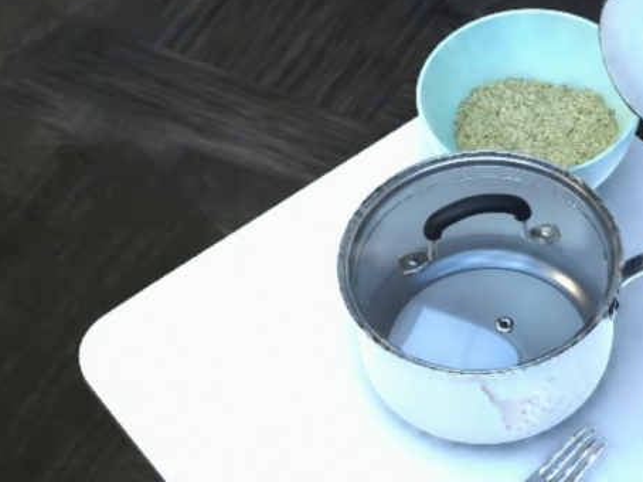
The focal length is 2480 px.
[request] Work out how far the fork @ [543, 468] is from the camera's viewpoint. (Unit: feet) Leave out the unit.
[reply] 5.0
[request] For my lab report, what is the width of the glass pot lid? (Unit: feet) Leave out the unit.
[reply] 0.6
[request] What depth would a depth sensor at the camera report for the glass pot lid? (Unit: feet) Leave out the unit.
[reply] 4.9
